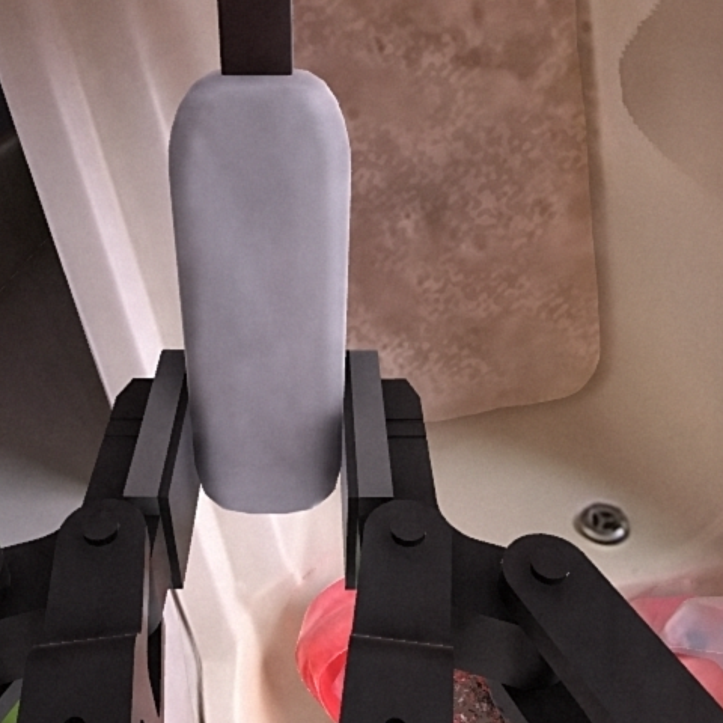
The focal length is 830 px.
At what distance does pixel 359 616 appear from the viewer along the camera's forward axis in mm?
105

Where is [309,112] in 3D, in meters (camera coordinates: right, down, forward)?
(-0.007, -0.034, 0.113)

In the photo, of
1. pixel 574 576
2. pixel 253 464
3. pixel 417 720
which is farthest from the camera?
pixel 253 464

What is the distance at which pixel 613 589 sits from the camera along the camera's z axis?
0.109 metres

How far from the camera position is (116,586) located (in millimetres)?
106

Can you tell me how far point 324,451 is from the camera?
0.138 meters

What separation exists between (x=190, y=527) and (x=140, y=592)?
0.034m

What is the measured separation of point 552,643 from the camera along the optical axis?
0.104 m

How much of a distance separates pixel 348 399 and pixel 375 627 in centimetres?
4.3

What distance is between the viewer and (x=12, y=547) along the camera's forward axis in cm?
11.6

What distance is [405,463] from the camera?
0.433 ft

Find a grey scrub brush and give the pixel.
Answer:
(261, 295)

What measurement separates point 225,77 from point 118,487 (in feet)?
0.206

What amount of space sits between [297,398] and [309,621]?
1.179 feet

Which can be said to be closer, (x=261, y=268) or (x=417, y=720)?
(x=417, y=720)

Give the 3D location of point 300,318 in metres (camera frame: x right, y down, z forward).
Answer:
(-0.010, -0.007, 0.127)

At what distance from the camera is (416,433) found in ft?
0.451

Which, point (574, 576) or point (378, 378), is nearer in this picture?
point (574, 576)
